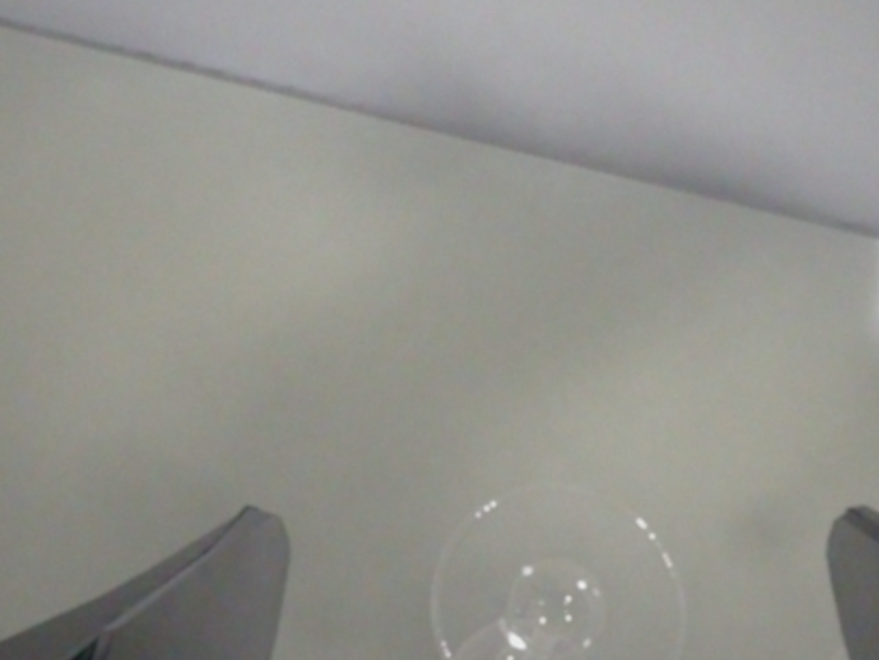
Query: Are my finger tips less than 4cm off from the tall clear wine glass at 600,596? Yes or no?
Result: no
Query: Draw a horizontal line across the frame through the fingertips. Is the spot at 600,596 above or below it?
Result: below
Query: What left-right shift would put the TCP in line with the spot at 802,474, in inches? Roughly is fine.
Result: 5 to the right
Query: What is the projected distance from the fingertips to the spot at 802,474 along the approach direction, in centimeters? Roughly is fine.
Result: 18
